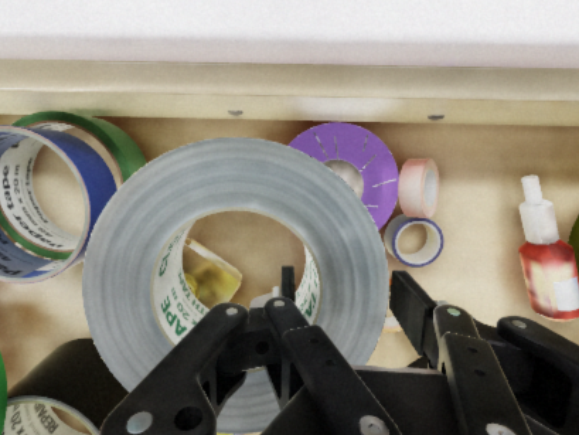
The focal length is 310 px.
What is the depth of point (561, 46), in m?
0.089
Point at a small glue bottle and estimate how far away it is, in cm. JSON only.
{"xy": [544, 286], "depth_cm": 18.7}
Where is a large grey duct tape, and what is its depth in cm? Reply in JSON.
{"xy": [153, 221], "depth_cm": 13.3}
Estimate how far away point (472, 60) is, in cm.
10.4
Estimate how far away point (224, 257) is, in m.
0.213
